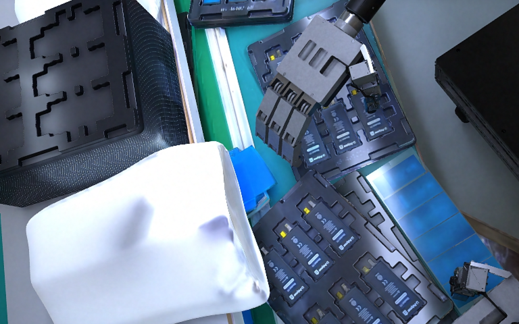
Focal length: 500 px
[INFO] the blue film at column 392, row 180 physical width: 1.5 inches
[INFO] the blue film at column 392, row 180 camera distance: 36.2 inches
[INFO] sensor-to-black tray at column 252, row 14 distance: 42.2 inches
